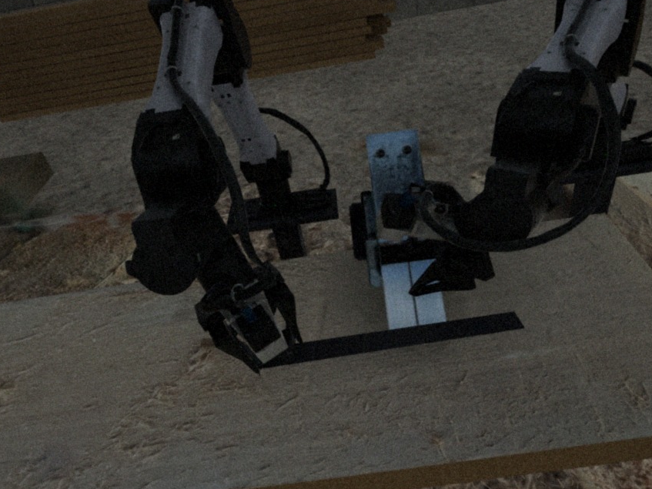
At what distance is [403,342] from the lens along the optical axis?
55.6 cm

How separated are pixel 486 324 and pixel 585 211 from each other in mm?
213

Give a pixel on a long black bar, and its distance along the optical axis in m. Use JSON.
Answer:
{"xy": [318, 351], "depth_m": 0.569}

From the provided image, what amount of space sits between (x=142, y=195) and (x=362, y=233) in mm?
300

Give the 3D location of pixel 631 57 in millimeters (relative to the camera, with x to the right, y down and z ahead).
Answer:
(375, -229, 604)

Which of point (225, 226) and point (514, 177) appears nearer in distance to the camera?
point (514, 177)

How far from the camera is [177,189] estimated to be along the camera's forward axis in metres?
0.50

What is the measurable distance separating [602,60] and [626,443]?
0.46 m

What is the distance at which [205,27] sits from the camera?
1.848 ft

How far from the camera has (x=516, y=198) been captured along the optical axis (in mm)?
419

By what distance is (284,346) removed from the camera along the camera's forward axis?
46.8cm

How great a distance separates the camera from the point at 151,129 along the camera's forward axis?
0.47m

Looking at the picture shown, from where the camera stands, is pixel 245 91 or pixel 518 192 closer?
pixel 518 192

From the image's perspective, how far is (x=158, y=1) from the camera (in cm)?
58.1

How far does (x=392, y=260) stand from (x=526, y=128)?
247 millimetres

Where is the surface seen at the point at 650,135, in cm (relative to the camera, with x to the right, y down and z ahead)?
(61.6, -20.6, 92.9)

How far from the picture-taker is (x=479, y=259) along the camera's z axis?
1.790 feet

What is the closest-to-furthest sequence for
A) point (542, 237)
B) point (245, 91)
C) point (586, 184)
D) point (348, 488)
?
point (542, 237), point (348, 488), point (245, 91), point (586, 184)
